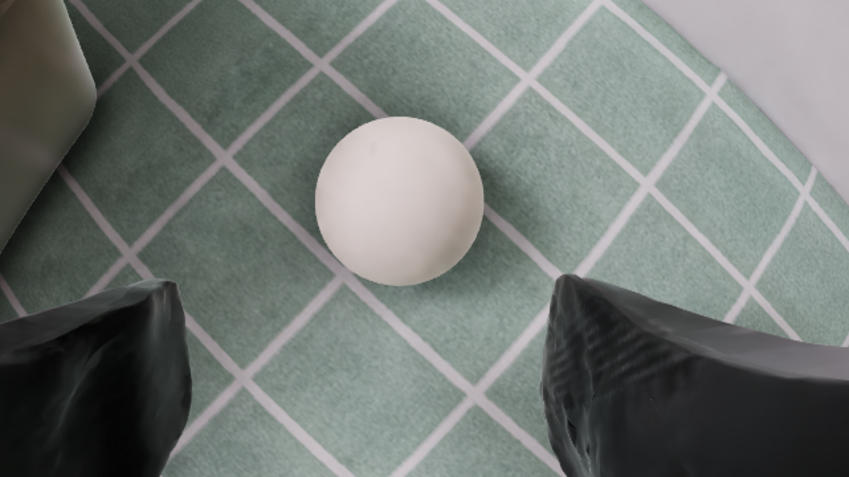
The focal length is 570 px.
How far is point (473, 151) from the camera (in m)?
0.160
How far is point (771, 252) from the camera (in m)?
0.151
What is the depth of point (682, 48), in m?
0.167
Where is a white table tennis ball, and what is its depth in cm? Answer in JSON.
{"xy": [375, 191], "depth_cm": 11.7}
